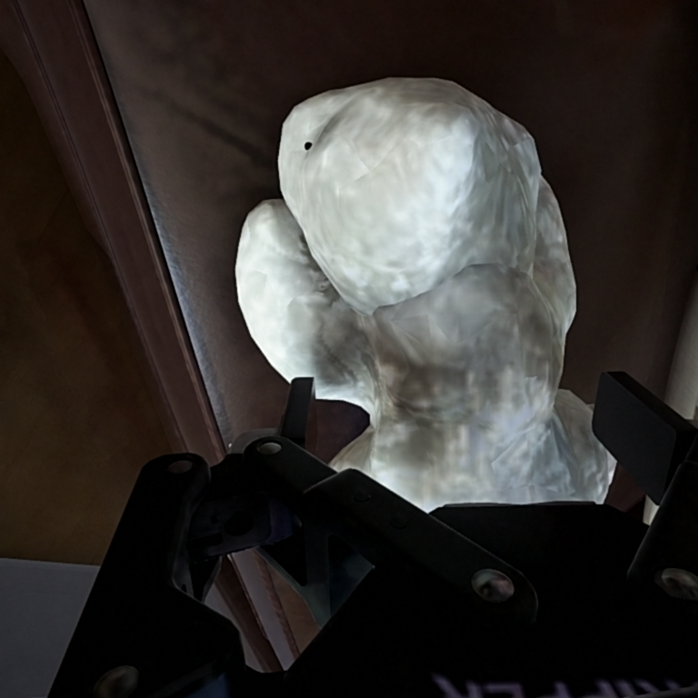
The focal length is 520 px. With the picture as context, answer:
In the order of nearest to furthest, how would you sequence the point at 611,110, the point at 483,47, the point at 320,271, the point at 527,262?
1. the point at 527,262
2. the point at 320,271
3. the point at 483,47
4. the point at 611,110

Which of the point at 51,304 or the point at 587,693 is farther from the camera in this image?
the point at 51,304

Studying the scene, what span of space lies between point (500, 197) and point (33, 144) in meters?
0.56

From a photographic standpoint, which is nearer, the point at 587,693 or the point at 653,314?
the point at 587,693

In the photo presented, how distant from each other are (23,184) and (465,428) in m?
0.57

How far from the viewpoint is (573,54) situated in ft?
0.72

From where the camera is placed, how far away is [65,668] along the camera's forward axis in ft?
0.22

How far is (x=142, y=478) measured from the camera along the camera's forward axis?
0.10 metres

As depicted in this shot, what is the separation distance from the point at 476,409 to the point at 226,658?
0.08 meters

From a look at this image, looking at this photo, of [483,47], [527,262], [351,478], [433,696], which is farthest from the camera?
[483,47]

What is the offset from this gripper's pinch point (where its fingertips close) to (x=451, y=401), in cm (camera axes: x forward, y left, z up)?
(-4.3, 0.8, -0.2)

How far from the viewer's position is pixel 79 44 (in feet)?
0.55

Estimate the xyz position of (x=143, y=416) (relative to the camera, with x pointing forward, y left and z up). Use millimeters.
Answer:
(668, 264, -87)

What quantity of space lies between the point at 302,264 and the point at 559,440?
0.309 ft

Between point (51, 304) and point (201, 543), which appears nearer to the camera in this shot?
point (201, 543)

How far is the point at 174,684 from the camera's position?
65 mm

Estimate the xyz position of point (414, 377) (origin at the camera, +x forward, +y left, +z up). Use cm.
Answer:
(13.3, -1.7, -0.7)

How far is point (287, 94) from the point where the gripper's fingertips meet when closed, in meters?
0.11

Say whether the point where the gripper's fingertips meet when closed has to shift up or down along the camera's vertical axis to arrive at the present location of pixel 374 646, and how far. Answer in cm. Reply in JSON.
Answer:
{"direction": "down", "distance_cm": 3.0}

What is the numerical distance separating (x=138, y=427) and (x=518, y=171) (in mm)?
632

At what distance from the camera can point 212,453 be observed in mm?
238

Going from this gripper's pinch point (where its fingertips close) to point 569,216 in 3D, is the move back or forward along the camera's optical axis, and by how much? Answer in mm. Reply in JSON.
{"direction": "forward", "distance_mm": 69}

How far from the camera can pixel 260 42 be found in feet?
0.56

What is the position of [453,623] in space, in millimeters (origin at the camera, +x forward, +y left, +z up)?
(72, -15, -38)

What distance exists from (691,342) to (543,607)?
11.83 inches

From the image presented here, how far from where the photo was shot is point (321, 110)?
143mm

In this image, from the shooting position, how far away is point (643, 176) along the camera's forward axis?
0.855 ft
